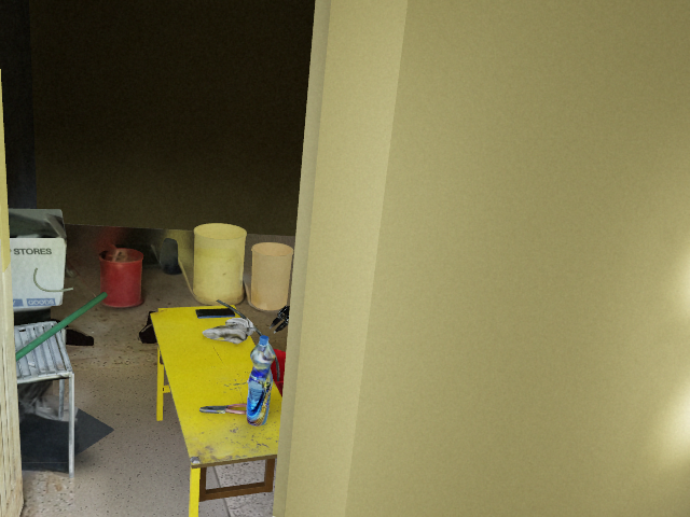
Can you tell how far the surface at (x=266, y=404) is from the camera in m? Just the number.
Answer: 2.46
How distant is the blue water bottle located at (x=262, y=390) from the rag located at (x=238, y=335) in m? Just the number.
Answer: 0.62
Estimate the distance that separates the surface at (x=258, y=411) and the green pipe located at (x=65, y=324). Report lengths in m. Just the number.
Answer: 1.12
How far would I have to move to get from the surface at (x=242, y=329) to the surface at (x=221, y=490) in a straight line in m? Just the number.
Answer: 0.78
What's the depth to the surface at (x=221, y=490) in m? Just the number.
Answer: 2.43
In terms of distance to the camera, which is greater: the green pipe located at (x=65, y=324) or the blue water bottle located at (x=262, y=390)?
Answer: green pipe
Of the two, the surface at (x=258, y=411) and the rag located at (x=238, y=335), which one is farther back?
Answer: rag located at (x=238, y=335)
Which object, the surface at (x=206, y=497) or the surface at (x=242, y=329), has more distance to the camera?
Answer: surface at (x=242, y=329)
